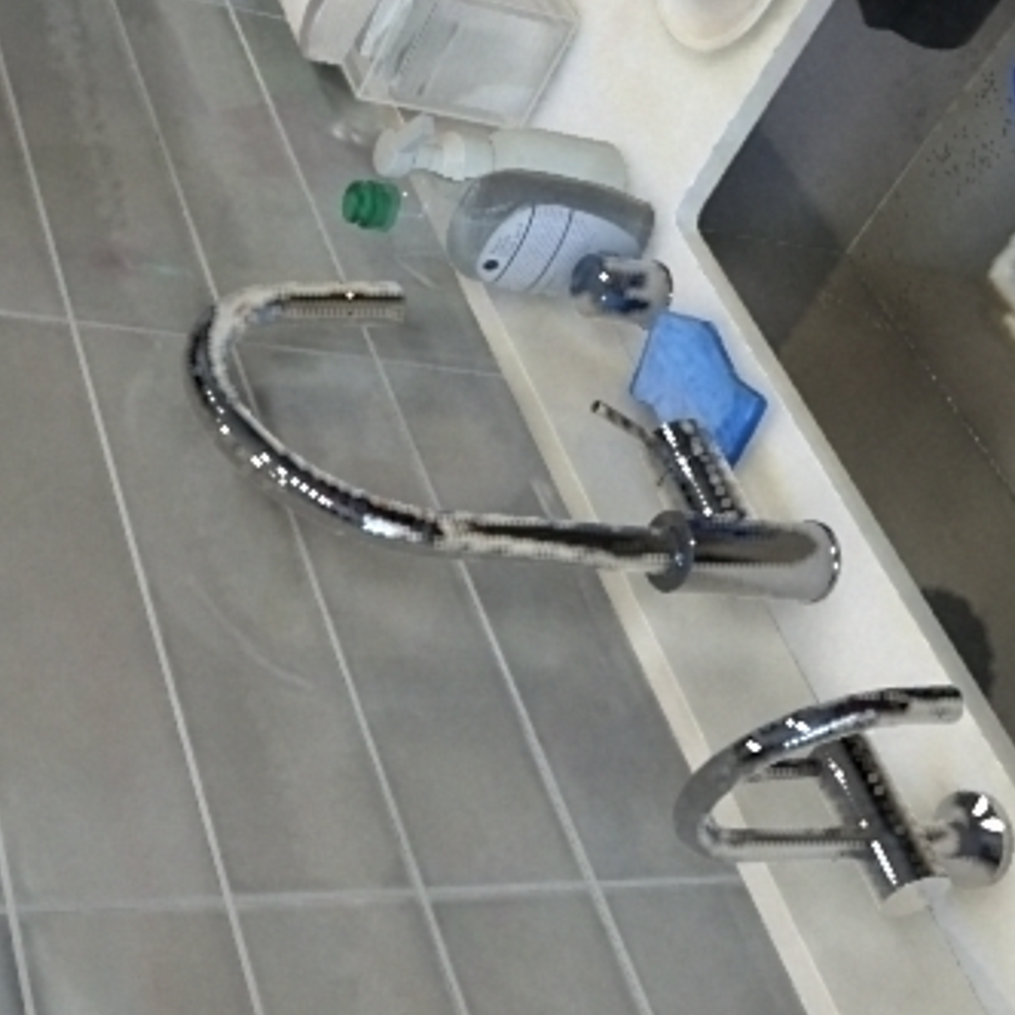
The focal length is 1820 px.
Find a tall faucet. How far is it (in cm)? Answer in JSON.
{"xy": [707, 527], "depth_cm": 104.6}
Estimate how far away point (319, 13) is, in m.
1.283
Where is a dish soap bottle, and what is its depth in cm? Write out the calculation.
Pixel: (447, 221)
Edges: (510, 287), (529, 171)
Size in the image = √((529 - 510)² + (287 - 171)²) = 118 px
Real size ≈ 8.1 cm
Depth = focal length × real size / size in the image = 1820 × 8.1 / 118 = 124.9 cm
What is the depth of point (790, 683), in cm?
109.5
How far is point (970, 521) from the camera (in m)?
1.144
